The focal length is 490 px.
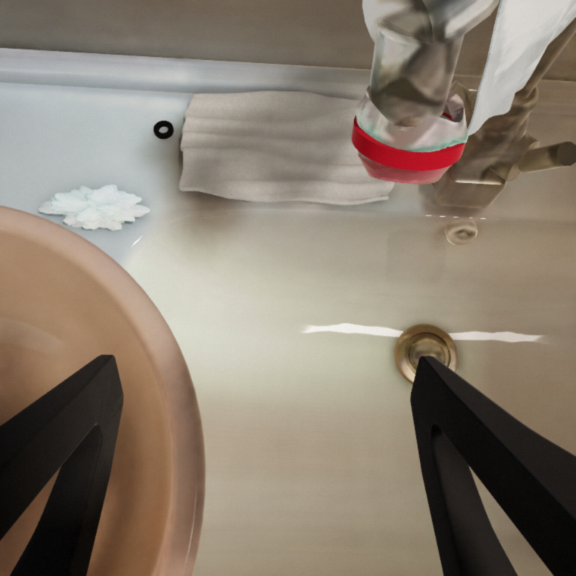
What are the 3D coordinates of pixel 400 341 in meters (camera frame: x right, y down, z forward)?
(0.111, 0.053, 0.483)

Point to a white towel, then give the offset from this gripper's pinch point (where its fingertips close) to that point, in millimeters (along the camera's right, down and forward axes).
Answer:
(525,32), offset (89, -111, 63)

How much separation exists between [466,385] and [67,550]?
79 millimetres

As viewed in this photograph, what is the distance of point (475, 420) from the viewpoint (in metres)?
0.081

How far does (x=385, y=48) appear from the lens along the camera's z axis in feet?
0.498

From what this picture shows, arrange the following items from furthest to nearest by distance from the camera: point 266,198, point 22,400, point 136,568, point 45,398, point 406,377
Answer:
point 406,377, point 266,198, point 22,400, point 136,568, point 45,398

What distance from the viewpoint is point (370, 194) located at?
1.252ft

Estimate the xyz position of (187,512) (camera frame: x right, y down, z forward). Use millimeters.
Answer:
(-45, 100, 220)

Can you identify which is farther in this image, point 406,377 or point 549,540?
point 406,377

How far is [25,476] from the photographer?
71 millimetres

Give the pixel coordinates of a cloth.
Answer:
[293,129]

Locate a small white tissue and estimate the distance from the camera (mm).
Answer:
(109, 203), 365 mm

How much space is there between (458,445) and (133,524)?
269 mm

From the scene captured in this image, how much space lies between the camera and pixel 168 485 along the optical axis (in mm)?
248

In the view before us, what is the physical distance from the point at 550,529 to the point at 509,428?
18 millimetres

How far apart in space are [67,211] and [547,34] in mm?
318

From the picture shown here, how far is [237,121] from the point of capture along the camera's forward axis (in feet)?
1.296

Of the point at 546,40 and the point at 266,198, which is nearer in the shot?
the point at 546,40

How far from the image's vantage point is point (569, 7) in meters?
0.185

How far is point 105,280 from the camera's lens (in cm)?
25.5
